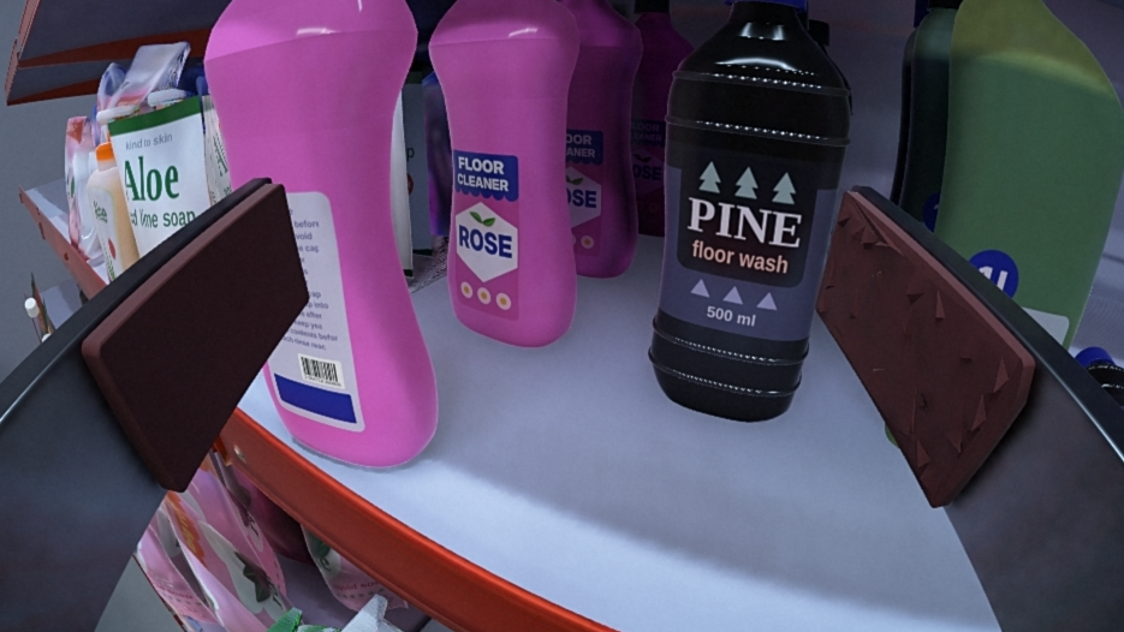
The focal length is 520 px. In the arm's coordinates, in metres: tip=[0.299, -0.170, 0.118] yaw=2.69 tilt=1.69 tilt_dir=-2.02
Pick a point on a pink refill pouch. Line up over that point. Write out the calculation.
Pink refill pouch: at (245, 598)
Spot straight below the gripper: (558, 613)
Offset right in the picture ~ -0.240 m
Offset up in the picture ~ 0.099 m
Picture right, in the arm's axes = (cos(yaw), sin(yaw)) = (cos(2.69), sin(2.69)) = (-0.900, 0.436)
Picture up, in the arm's axes = (-sin(yaw), cos(yaw)) = (-0.436, -0.900)
Move = offset right * picture right + offset up * picture up = -0.240 * (-0.900, 0.436) + 0.099 * (-0.436, -0.900) = (0.173, -0.194) m
New position = tip + move = (0.299, -0.170) + (0.173, -0.194) = (0.472, -0.364) m
Distance to move = sqrt(0.173**2 + (-0.194)**2) = 0.260 m
Already lined up (within 0.02 m)? 0.260 >= 0.02, so no
